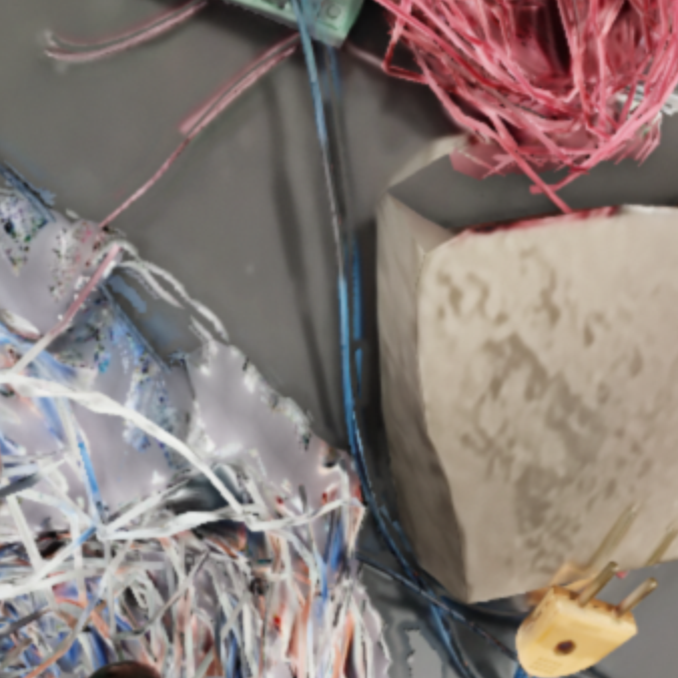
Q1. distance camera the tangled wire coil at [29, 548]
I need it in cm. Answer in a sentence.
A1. Measured from the camera, the tangled wire coil at [29, 548] is 18.1 cm away.

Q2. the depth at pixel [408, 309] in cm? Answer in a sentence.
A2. Relative to the camera, pixel [408, 309] sits at a depth of 21.7 cm.

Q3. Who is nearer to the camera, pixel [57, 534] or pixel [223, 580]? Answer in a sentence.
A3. Comparing pixel [57, 534] and pixel [223, 580], the smaller distance from the camera belongs to pixel [57, 534].

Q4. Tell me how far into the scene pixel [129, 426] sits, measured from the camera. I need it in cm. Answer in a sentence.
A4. Seen from the camera, pixel [129, 426] lies at a depth of 21.1 cm.

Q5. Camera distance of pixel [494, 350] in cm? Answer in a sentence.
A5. Pixel [494, 350] lies at roughly 21.9 cm from the camera.

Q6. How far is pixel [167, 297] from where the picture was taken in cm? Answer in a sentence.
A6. From where the picture was taken, pixel [167, 297] is about 22.5 cm away.

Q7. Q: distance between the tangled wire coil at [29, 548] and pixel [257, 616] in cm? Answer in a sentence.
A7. Taking depth into account, the tangled wire coil at [29, 548] and pixel [257, 616] are 7.9 cm apart.

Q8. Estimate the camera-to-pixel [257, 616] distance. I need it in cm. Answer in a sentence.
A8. Pixel [257, 616] has a depth from the camera of 22.9 cm.

